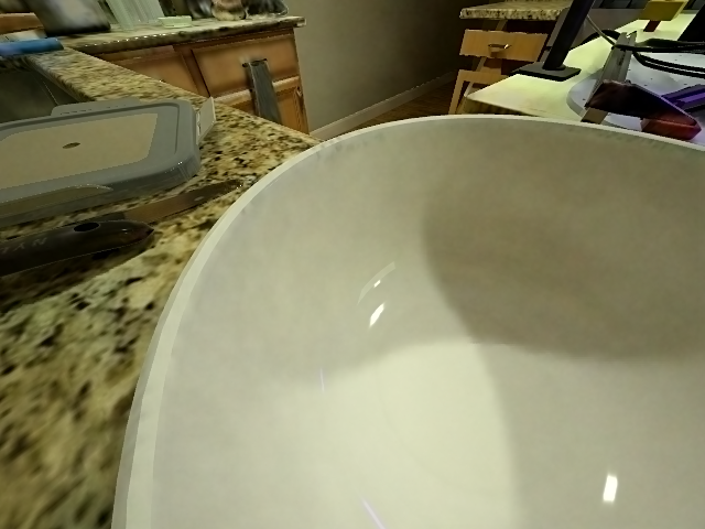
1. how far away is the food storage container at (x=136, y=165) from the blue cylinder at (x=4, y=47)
The distance is about 0.815 m.
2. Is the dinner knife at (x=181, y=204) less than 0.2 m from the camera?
yes
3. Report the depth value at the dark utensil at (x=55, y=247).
Depth: 0.100 m.
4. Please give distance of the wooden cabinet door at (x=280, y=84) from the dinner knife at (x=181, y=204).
Around 1.356 m.
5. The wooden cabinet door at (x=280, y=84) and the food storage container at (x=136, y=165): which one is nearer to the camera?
The food storage container is the nearer one.
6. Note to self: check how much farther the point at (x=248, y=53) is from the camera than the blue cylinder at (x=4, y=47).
Roughly 0.490 m.
